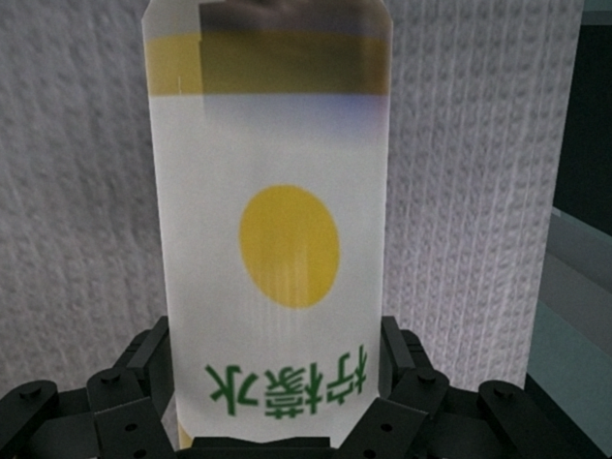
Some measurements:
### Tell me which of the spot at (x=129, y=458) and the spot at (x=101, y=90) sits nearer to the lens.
The spot at (x=129, y=458).

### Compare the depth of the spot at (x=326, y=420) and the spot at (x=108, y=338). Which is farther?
The spot at (x=108, y=338).

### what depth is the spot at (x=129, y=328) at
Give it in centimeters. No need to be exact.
22 centimeters.

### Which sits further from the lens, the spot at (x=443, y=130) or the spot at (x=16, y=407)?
The spot at (x=443, y=130).

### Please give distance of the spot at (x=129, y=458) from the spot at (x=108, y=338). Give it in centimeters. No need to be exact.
15 centimeters.

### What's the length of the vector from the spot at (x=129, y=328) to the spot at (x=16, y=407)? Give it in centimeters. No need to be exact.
11 centimeters.

